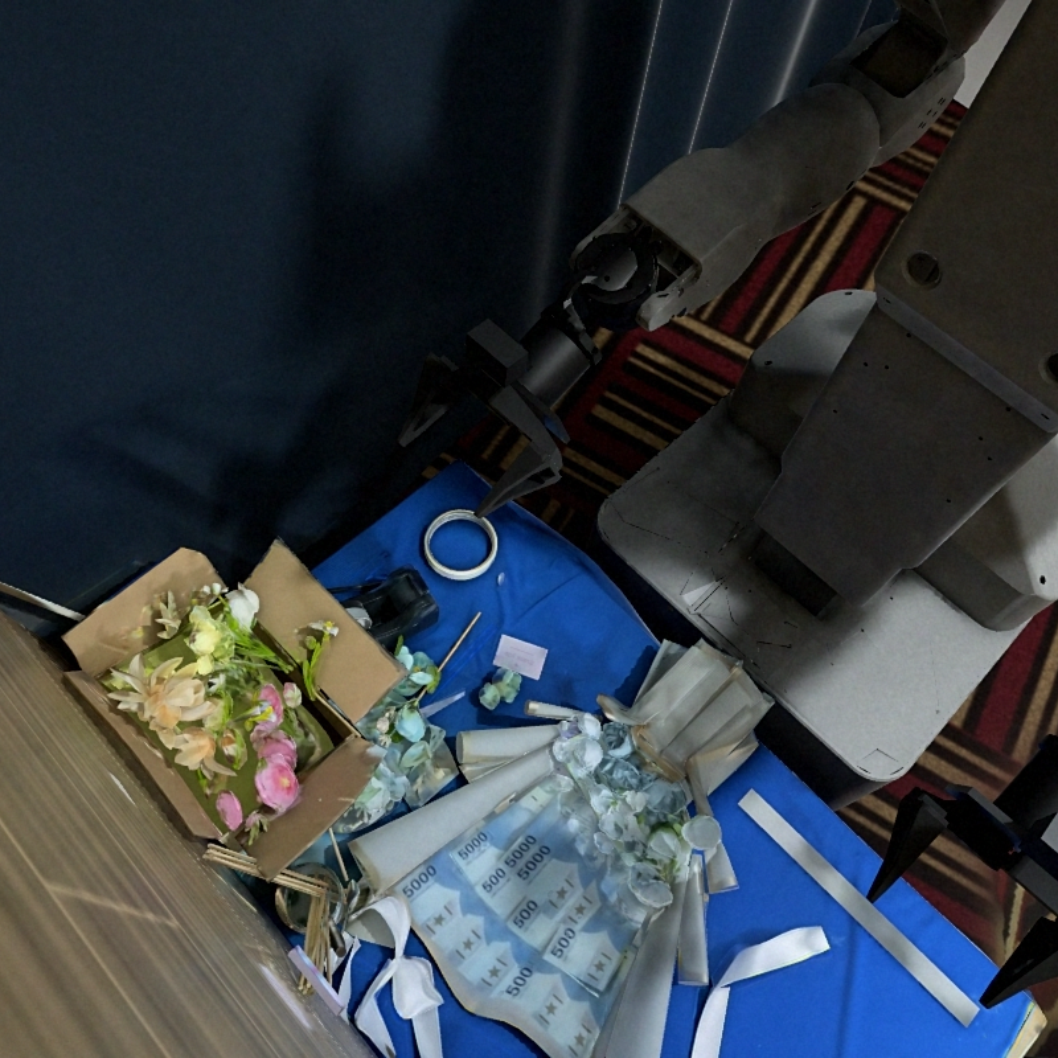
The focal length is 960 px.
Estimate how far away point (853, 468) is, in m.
0.977
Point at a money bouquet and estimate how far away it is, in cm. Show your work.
Location: (548, 854)
Opposite edges: (456, 996), (764, 692)
Apparent span = √((764 − 456)² + (996 − 692)²) = 433 px
Real span ≈ 45.5 cm
Depth = focal length × real span ÷ apparent span = 960 × 45.5 ÷ 433 = 100.9 cm
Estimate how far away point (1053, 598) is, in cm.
114.6
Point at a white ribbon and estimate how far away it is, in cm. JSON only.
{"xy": [421, 993], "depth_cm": 96.0}
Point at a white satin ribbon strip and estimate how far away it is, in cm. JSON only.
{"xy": [790, 951], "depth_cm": 100.3}
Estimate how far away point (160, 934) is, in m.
0.472
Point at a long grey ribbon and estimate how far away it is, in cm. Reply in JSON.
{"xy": [921, 963], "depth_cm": 100.8}
